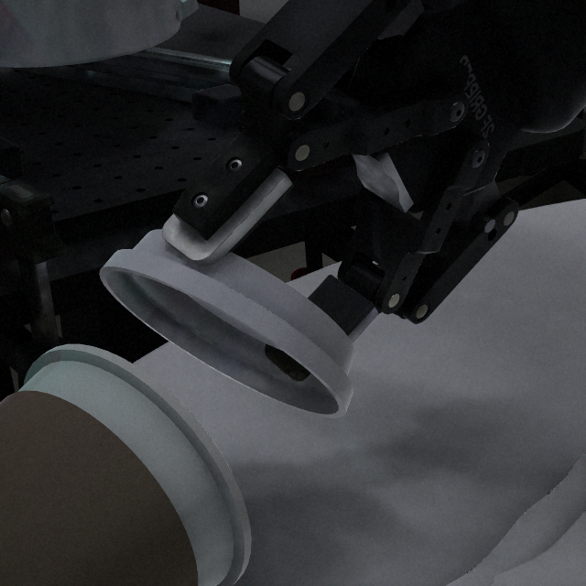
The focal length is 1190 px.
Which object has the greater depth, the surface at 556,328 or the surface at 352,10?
The surface at 556,328.
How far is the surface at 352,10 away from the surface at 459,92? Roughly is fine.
5 centimeters.
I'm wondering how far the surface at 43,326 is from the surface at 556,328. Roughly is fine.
23 centimeters.
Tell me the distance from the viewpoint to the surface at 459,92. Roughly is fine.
37 centimeters.
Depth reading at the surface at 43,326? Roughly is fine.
55 centimeters.
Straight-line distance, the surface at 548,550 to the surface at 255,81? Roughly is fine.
16 centimeters.
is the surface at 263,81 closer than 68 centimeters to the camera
Yes.
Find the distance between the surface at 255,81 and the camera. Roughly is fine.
33 centimeters.
